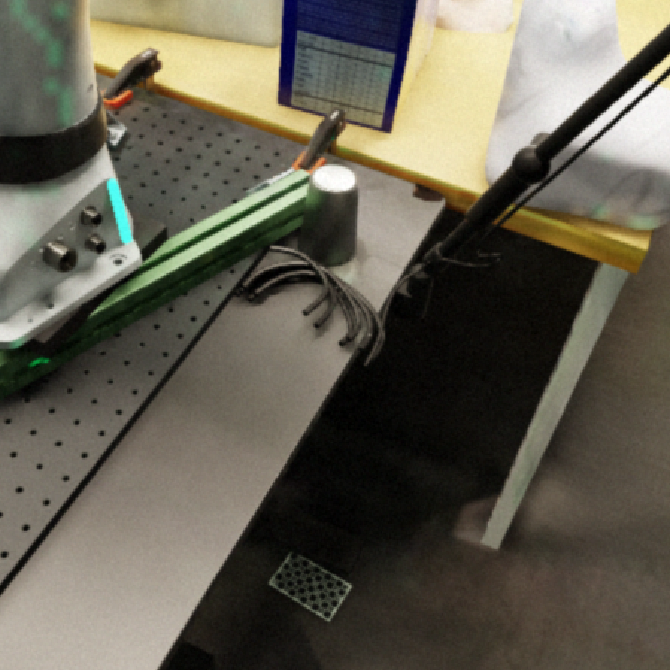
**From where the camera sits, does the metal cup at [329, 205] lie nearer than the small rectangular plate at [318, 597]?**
yep

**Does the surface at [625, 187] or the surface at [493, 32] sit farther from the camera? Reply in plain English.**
The surface at [493, 32] is farther.

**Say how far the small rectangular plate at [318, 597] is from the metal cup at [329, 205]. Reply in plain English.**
I get 811 mm.

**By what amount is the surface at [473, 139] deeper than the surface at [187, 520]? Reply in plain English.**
Estimated 407 mm.

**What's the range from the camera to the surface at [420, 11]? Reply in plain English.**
Its depth is about 988 mm.

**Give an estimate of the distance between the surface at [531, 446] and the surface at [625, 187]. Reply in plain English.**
My estimate is 488 mm.

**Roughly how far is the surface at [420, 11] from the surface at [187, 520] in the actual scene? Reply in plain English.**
648 mm or so.

